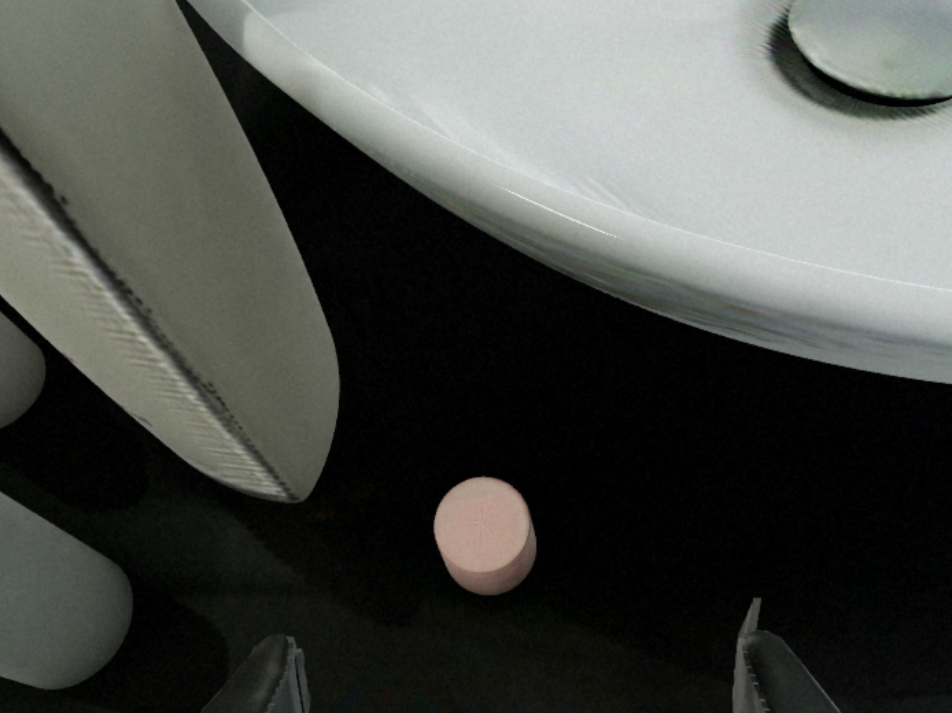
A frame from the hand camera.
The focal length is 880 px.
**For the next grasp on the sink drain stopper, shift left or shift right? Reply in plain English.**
For the sink drain stopper, it's right.

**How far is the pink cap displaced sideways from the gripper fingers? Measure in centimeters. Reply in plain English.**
My estimate is 1.0 centimeters left.

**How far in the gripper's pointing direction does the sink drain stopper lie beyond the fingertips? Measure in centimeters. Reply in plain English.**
Something like 22.8 centimeters.

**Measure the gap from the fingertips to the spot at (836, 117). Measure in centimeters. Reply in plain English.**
I estimate 21.8 centimeters.

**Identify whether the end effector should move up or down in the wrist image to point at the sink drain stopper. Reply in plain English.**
Up from the camera's view.

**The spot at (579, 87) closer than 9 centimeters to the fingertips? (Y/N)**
N

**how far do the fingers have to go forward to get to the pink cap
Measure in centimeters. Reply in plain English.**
Something like 8.9 centimeters.

